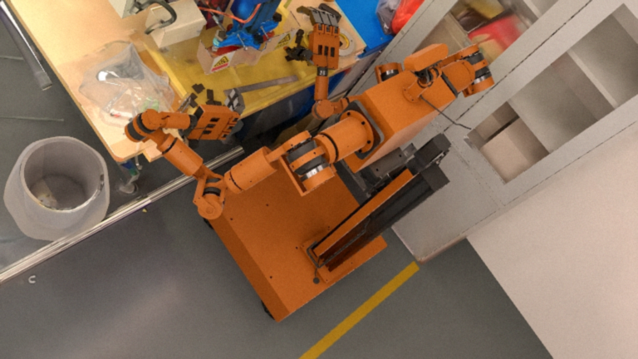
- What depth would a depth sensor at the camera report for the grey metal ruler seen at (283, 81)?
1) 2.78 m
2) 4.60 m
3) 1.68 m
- 1) 2.78 m
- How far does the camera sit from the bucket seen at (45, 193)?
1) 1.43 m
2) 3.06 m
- 2) 3.06 m
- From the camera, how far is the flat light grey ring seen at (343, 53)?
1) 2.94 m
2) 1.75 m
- 1) 2.94 m
